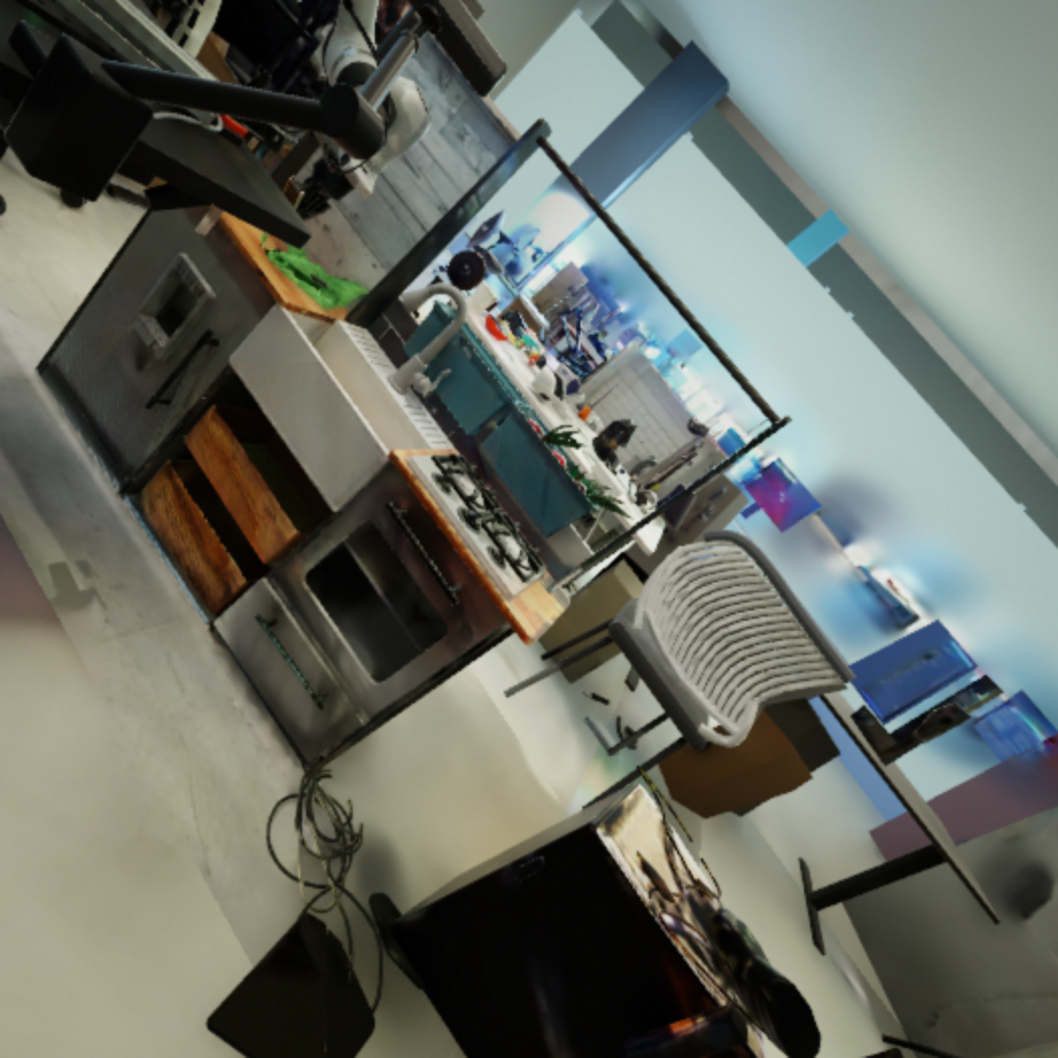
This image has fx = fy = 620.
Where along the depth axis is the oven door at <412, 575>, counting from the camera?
1.083 m
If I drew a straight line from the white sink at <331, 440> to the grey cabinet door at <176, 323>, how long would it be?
0.436 m
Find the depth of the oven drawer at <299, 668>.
1.142 m
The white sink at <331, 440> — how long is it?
0.353 m
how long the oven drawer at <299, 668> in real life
0.332 m
